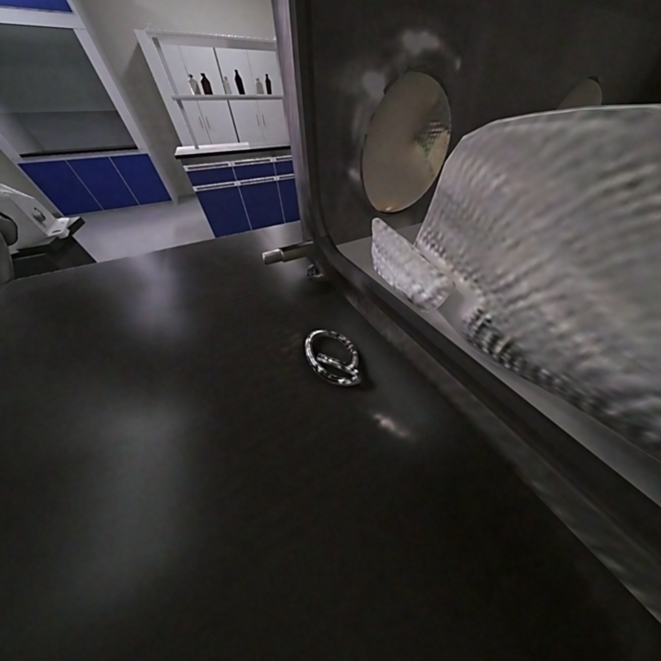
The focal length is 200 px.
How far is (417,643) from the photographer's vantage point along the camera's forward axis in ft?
0.27

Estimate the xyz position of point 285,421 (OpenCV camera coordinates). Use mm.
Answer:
(-32, 66, 144)

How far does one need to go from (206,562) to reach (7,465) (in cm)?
15.6

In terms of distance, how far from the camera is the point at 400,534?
0.336ft

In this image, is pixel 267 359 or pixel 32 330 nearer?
pixel 267 359

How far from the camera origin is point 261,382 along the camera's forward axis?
16.6 cm

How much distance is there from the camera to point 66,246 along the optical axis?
46.5 cm

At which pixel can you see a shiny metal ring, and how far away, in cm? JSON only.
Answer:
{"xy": [328, 360], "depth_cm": 16.3}

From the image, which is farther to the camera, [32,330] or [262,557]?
[32,330]

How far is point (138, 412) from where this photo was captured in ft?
0.50

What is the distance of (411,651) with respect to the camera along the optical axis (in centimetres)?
8.0

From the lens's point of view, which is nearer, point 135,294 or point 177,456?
point 177,456

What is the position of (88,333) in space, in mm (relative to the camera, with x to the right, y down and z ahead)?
(-260, 4, 213)

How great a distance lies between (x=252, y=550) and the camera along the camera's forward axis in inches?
3.95

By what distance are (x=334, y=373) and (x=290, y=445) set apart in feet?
0.21

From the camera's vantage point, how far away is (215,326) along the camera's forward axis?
0.21 meters

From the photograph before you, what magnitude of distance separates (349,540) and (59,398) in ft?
0.80

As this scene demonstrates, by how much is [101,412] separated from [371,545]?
0.21 m
